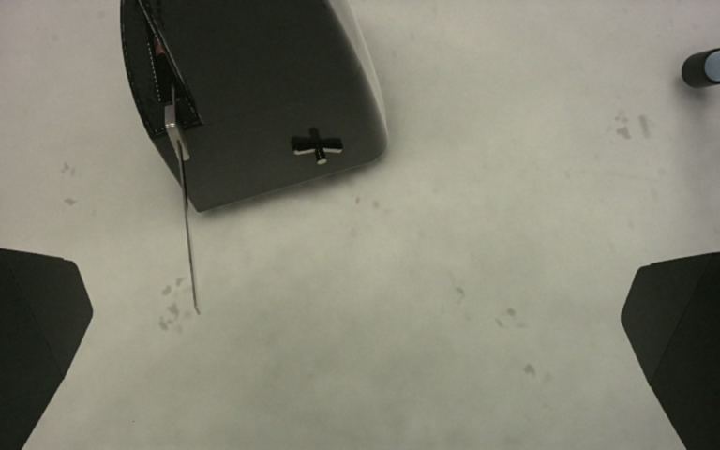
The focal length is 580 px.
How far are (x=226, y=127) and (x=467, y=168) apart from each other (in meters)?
0.116

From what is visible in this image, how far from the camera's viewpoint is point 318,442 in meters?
0.246

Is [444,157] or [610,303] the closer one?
[610,303]

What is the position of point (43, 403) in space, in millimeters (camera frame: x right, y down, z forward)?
(-47, 26, 85)

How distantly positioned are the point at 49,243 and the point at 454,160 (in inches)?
7.99

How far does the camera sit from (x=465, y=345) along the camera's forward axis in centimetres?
25.3

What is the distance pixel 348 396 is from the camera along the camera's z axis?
25.1 cm

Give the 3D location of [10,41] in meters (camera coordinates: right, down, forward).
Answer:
(-0.197, -0.103, 0.327)

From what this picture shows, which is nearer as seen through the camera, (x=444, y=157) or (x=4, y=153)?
(x=444, y=157)

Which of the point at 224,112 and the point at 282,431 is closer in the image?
the point at 224,112

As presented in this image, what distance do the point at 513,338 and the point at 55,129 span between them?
25.4 centimetres

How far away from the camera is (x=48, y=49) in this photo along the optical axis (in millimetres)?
323

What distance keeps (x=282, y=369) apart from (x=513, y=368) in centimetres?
10.0

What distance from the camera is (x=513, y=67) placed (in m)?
0.293

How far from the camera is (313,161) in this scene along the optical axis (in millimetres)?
265

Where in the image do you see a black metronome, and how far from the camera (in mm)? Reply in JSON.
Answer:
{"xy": [206, 97], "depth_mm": 209}

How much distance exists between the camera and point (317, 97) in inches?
8.85

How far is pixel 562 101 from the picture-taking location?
0.285 metres
